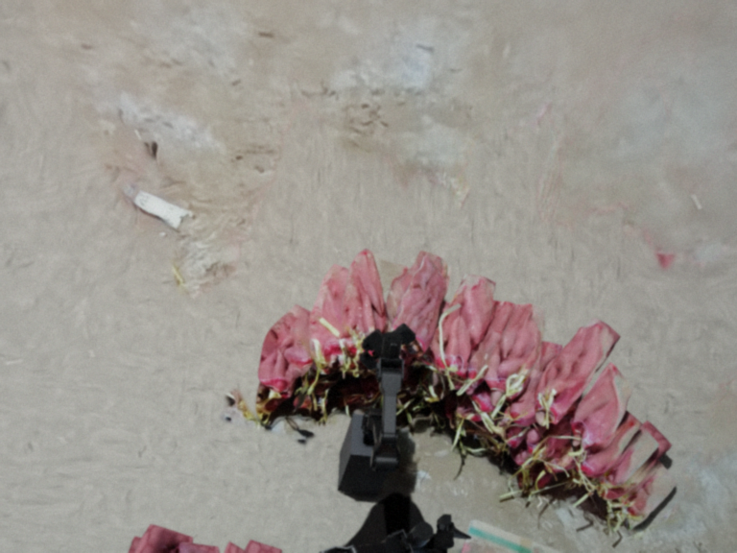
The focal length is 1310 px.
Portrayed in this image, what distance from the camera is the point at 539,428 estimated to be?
169.87 inches

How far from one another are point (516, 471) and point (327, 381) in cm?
72.1

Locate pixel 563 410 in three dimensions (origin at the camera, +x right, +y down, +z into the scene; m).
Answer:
(0.619, 0.425, 4.161)

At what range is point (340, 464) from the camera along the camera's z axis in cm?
451.0

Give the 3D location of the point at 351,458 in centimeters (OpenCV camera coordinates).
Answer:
(-5.4, 58.6, 422.5)

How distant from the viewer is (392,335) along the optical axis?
396.1 cm

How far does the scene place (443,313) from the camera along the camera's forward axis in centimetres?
421.9

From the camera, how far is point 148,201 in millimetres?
4914

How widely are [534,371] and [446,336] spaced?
318 mm

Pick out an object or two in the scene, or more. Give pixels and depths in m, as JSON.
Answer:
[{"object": "tied bag", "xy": [452, 326], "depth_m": 4.221}]

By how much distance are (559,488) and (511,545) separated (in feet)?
1.529

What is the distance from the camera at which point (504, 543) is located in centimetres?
416.3

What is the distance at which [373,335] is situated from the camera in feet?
13.229

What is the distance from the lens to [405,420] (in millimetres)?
4581

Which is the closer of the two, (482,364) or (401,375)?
(401,375)

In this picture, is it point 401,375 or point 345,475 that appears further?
point 345,475

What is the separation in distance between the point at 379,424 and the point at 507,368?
471mm
